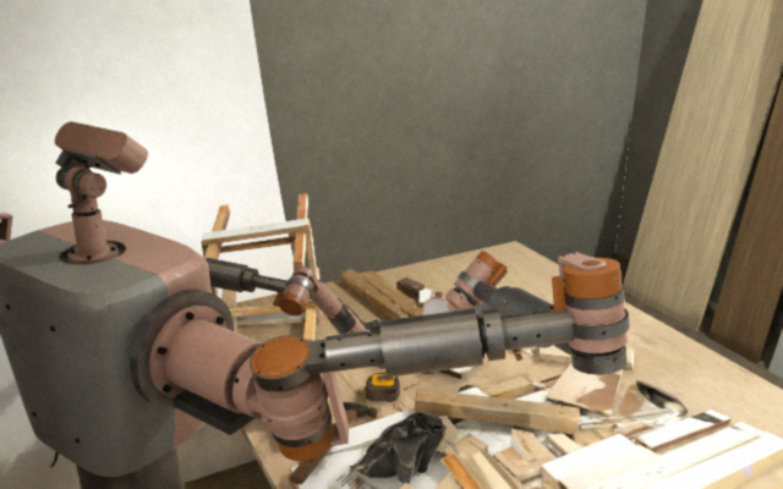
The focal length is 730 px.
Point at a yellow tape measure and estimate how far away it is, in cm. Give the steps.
Position in the image: (389, 394)
Endpoints: (364, 387), (400, 387)
Apparent span = 400 − 364 = 36 px
Real span ≈ 8.3 cm
Depth = focal length × real span ÷ apparent span = 730 × 8.3 ÷ 36 = 168.3 cm
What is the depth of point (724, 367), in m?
1.85
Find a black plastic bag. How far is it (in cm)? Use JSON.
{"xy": [395, 445], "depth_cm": 140.4}
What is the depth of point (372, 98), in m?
3.27
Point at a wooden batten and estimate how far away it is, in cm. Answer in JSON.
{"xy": [357, 280], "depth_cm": 225.8}
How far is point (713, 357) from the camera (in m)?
1.89
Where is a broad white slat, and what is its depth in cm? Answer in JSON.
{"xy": [582, 465], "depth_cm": 147.2}
